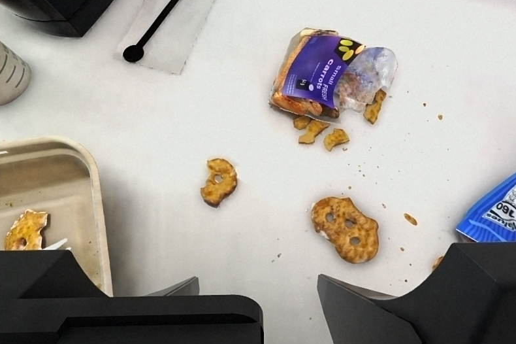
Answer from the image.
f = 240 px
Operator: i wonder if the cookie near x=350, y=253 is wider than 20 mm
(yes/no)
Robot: yes
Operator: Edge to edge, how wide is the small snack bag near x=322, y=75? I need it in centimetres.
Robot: about 10.0 cm
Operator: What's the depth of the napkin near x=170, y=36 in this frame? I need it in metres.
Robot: about 0.274 m
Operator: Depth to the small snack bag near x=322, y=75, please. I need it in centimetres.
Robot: about 20.8 cm
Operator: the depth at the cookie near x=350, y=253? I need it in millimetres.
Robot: about 199 mm
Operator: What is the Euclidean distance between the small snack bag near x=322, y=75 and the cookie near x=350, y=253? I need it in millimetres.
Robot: about 150 mm
